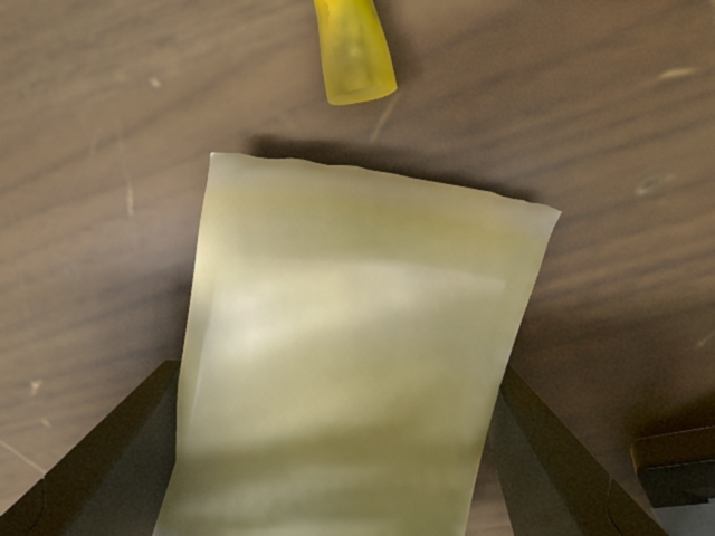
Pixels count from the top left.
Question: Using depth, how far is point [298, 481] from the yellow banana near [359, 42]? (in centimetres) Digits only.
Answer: 9.5

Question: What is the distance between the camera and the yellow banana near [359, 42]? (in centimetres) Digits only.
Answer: 8.7

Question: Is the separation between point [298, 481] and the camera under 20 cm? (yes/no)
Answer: Yes

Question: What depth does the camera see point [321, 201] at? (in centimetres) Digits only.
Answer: 9.2

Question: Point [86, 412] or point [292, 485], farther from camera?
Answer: point [86, 412]

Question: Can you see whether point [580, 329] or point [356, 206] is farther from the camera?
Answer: point [580, 329]

